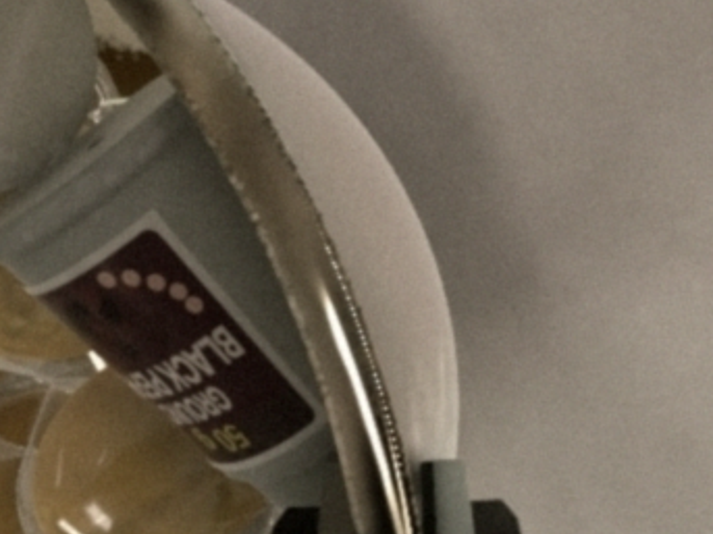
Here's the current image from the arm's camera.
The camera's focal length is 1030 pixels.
Operator: For this image, determine the depth of point (364, 354).
Robot: 113 millimeters.
Operator: Identify whichever of point (368, 481) and point (599, 431) lies farther from the camera.
Robot: Point (599, 431).
Operator: What's the z-distance of point (262, 109) from the camera?
Robot: 114 millimeters.
